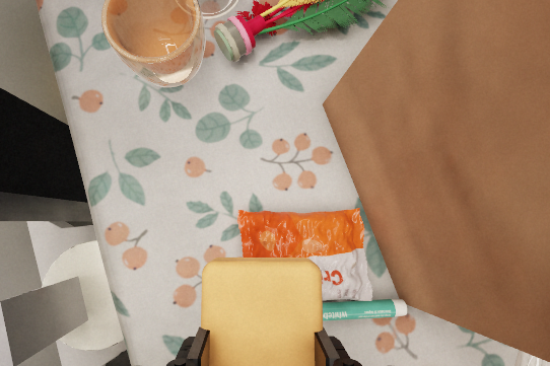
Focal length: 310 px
vertical offset, wrist-cam image, gripper line to the colourful feather toy located at (235,27)
Round it.
24 centimetres up.
Along the gripper's pointing direction, how far is the fingertip plane from the colourful feather toy located at (235,27)? Round it.
11 centimetres.
The green marker, relative to the gripper: left side or right side?
Right.
Gripper frame: the amber clear cup located at (143,30)'s up/down offset from the tool axis? Round it.
24 centimetres up.
What's the depth of the amber clear cup located at (143,30) in this frame? Round it.
30 centimetres.
How far do I need to slide sideways to line up with the colourful feather toy located at (235,27)? Round it.
2 centimetres to the left.
Relative to my fingertips, how far to the side is the amber clear cup located at (143,30)? Round it.
11 centimetres to the left.
